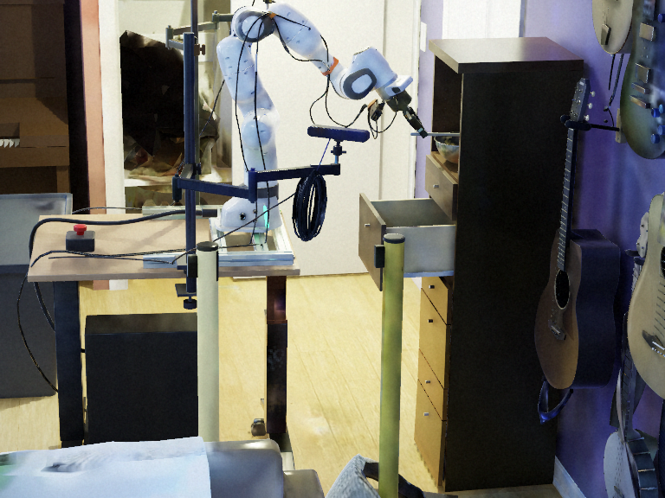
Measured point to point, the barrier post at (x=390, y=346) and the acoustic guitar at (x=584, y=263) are 63 cm apart.
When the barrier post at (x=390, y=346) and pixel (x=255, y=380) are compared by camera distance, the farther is pixel (x=255, y=380).
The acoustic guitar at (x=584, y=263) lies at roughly 420 cm from the camera.
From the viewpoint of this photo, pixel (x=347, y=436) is 531 cm away.
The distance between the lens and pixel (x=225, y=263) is 453 cm.
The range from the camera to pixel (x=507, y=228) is 464 cm.
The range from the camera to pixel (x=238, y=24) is 449 cm.
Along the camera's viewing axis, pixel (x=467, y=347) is 475 cm out.
